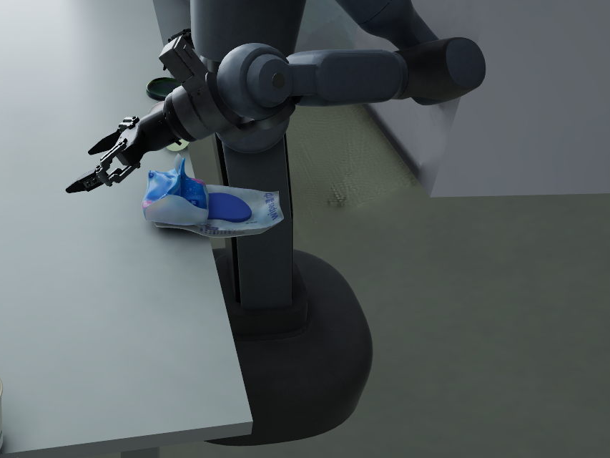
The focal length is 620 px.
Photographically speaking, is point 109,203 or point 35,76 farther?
point 35,76

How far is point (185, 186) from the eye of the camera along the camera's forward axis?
42.05 inches

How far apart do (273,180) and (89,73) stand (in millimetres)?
582

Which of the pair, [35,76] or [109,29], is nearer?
[35,76]

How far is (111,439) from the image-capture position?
698 mm

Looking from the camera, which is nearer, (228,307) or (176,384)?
(176,384)

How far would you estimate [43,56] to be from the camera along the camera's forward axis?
1530mm

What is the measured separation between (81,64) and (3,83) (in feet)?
0.671

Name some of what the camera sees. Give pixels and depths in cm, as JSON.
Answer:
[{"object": "blue tissue pack", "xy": [161, 193], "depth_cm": 101.4}]

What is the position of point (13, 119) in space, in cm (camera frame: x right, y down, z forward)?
(-58.9, -22.1, 125.2)

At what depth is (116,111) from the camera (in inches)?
52.98

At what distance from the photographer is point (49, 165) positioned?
3.721 ft

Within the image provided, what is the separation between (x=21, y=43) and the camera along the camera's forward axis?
5.168ft

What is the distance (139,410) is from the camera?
2.408 feet

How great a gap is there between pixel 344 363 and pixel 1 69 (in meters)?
1.055

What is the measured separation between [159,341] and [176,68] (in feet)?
1.167

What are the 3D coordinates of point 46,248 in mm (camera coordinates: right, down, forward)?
(-395, 30, 946)

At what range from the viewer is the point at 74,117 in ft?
4.251
